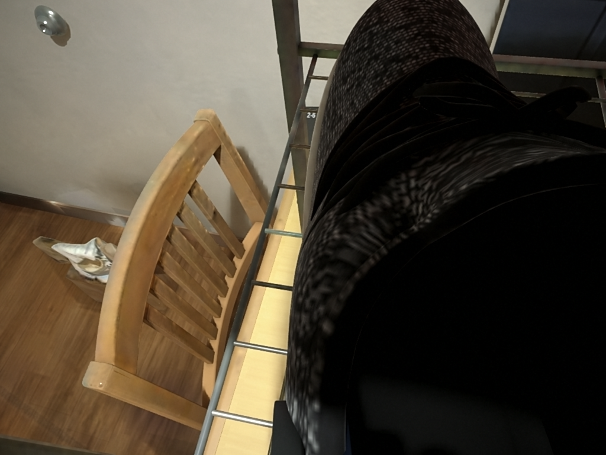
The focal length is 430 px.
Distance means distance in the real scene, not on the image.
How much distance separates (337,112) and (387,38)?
0.131 ft

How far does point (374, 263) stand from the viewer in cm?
9.3

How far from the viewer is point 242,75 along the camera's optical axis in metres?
0.875

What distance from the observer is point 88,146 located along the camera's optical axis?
125.7 cm

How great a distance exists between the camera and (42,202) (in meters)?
1.678

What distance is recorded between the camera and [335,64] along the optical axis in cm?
23.1

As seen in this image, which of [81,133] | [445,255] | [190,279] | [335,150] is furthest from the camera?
[81,133]

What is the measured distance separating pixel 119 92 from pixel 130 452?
3.294 ft

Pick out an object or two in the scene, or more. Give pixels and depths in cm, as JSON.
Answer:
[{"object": "wooden chair", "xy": [102, 374], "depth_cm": 52.0}, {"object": "shoe rack", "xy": [286, 44], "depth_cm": 31.0}, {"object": "paper bag", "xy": [90, 268], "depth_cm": 122.2}]

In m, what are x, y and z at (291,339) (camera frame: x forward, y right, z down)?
(0.110, -0.003, 0.028)

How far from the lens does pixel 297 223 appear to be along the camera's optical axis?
732mm

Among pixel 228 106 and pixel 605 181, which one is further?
pixel 228 106

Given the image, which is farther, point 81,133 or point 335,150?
point 81,133

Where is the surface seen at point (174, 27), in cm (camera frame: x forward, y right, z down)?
(81.7, -24.2, -37.7)

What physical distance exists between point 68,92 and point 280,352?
110.7 cm

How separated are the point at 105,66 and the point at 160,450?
104.7cm

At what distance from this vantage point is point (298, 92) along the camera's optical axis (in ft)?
1.135

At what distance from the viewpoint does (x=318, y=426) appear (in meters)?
0.094
